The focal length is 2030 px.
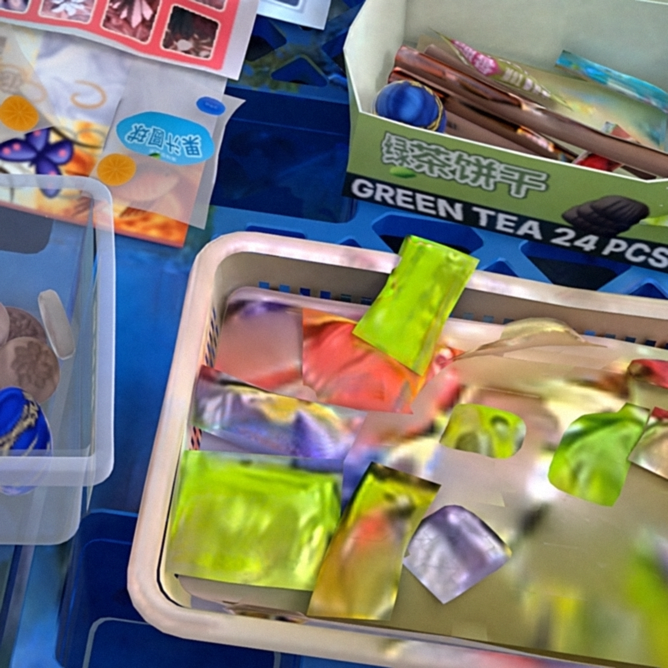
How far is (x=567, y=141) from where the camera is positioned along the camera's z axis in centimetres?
129.7

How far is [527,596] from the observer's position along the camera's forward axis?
3.592 ft

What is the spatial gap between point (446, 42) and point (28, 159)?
0.978 feet

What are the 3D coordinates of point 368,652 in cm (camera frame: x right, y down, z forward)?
(1.8, 16.6, 105.8)

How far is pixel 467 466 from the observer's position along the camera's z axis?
112.8 cm

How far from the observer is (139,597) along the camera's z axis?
106.1 centimetres

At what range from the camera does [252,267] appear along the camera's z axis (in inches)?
47.18

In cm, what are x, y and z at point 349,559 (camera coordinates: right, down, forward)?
(0.8, 11.9, 107.8)

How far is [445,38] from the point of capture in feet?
4.45

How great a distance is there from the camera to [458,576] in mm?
1093

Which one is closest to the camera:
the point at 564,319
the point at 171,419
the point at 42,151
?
the point at 171,419

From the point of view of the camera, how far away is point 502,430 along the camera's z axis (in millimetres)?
1140

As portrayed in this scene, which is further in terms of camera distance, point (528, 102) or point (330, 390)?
point (528, 102)

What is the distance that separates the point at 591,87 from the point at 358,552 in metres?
0.43

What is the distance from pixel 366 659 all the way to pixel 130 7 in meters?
0.49

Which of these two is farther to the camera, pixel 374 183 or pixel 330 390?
pixel 374 183

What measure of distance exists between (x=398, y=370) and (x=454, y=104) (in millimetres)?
243
